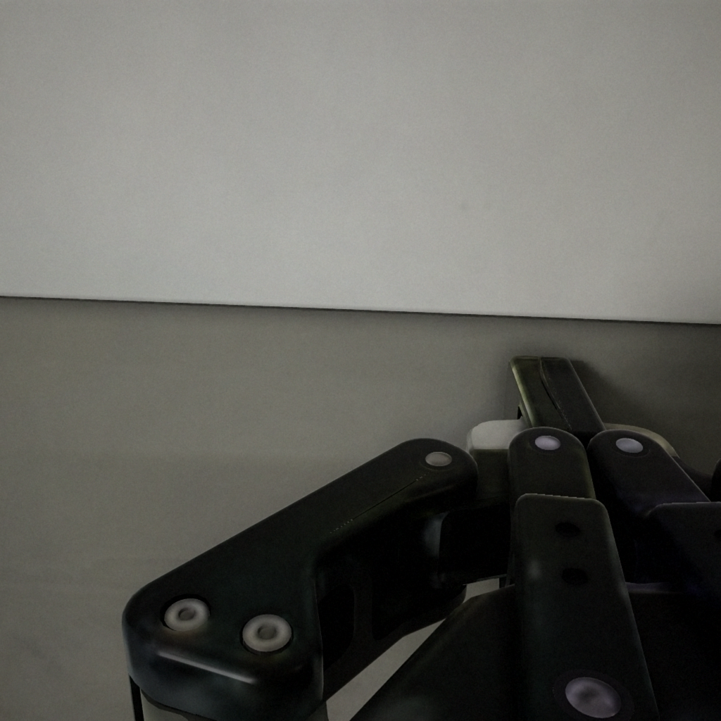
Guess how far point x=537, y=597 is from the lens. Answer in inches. About 3.3 in.
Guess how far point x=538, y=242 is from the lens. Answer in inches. About 6.2 in.
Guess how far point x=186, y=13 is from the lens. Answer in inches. About 5.7 in.
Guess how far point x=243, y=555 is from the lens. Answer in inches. About 3.8 in.
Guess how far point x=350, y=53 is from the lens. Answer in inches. About 5.7 in.
